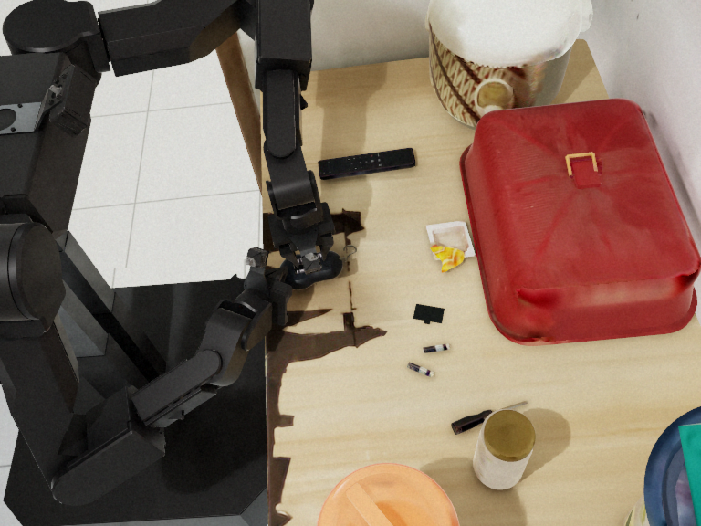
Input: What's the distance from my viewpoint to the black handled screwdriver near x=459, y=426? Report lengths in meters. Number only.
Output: 1.07
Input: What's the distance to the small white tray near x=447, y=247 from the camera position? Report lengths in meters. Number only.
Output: 1.24
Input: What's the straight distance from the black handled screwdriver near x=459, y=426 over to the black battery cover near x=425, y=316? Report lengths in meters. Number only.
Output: 0.20
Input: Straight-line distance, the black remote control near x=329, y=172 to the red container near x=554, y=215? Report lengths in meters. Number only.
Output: 0.45
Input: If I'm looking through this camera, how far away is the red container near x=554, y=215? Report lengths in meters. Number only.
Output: 1.11
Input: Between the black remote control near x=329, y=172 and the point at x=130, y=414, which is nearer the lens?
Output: point at x=130, y=414
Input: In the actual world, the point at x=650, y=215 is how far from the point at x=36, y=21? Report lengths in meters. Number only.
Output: 0.97
